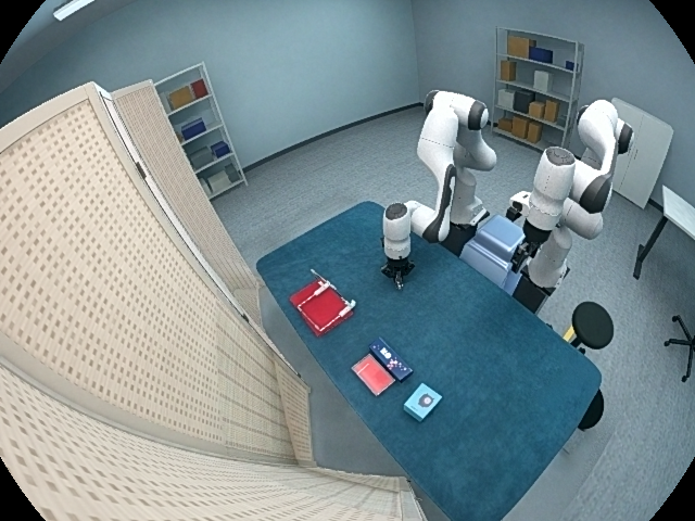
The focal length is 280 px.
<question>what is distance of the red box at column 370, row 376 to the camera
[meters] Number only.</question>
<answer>0.81</answer>
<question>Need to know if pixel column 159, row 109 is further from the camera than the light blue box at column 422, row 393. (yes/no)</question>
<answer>yes</answer>
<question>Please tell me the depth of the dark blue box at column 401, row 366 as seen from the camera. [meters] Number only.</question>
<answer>0.80</answer>
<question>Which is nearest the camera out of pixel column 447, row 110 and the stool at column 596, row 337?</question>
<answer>pixel column 447, row 110</answer>
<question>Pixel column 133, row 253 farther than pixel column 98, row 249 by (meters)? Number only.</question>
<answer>0.10</answer>
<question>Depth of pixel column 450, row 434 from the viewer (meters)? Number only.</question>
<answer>0.65</answer>
